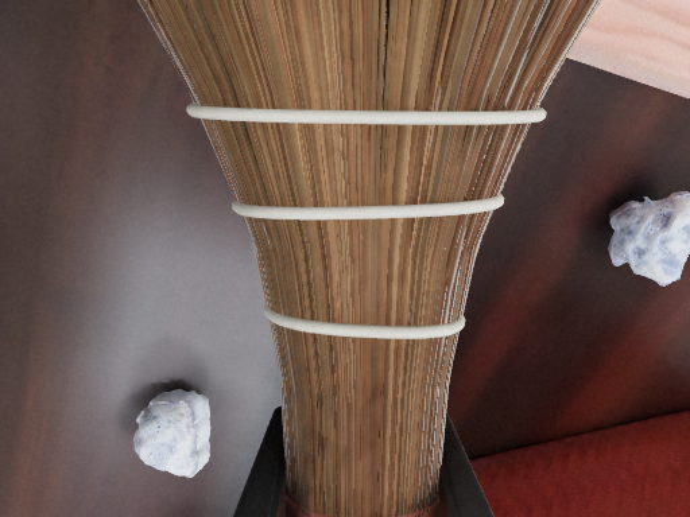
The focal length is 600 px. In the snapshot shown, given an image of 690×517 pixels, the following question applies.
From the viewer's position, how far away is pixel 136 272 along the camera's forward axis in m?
0.275

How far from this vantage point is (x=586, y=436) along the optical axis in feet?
1.469

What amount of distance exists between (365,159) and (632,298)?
0.346 meters

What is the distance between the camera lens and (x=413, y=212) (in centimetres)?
7.8

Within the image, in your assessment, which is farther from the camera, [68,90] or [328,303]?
[68,90]

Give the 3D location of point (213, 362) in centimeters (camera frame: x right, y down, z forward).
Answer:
(-7.0, 5.5, 32.0)

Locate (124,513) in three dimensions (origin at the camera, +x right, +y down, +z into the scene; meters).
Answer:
(-0.138, 0.160, 0.378)

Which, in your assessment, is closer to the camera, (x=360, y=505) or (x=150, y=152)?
(x=360, y=505)

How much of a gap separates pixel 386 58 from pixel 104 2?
0.170 metres

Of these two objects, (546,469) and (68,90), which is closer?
(68,90)

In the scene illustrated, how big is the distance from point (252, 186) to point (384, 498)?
0.160 feet

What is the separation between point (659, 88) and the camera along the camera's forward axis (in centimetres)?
28.3

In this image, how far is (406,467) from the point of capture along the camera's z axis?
0.287ft

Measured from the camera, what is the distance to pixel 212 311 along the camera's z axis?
0.299 meters

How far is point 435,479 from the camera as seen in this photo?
3.63 inches

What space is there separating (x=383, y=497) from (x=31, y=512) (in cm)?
34.9

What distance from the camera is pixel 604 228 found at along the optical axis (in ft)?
1.085
